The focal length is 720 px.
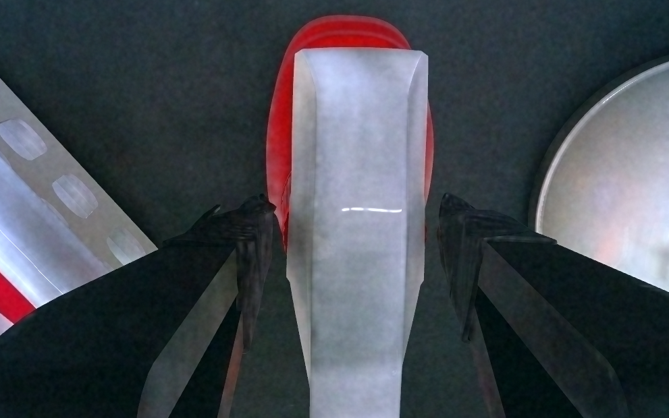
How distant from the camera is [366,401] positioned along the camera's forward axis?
12.1 centimetres

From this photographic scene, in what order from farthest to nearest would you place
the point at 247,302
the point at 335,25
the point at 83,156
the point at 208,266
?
the point at 83,156, the point at 335,25, the point at 247,302, the point at 208,266

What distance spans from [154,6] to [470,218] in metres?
0.175

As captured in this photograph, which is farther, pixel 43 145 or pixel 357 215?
pixel 43 145

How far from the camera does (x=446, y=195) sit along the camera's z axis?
14.3 centimetres

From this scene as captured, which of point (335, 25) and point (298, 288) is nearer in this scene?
point (298, 288)

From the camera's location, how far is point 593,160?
0.245 m

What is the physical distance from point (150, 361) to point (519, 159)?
225 millimetres

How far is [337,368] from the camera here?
119 mm

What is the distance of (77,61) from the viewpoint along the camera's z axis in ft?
0.876

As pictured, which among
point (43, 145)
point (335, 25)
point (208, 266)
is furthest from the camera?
point (43, 145)

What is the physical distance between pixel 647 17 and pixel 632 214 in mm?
80

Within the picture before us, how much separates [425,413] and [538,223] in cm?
10.2

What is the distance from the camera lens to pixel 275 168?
0.176 metres

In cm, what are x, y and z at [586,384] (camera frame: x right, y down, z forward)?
(2.9, 2.0, 8.2)

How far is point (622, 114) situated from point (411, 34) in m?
0.079

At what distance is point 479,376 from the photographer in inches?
5.00

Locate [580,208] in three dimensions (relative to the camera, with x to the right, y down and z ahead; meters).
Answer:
(0.084, 0.000, 0.245)

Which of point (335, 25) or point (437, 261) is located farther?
point (437, 261)

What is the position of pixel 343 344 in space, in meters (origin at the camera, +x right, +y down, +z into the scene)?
(0.002, 0.022, 0.117)

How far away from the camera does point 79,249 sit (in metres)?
0.182

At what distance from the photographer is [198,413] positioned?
113mm

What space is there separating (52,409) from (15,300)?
0.202 m
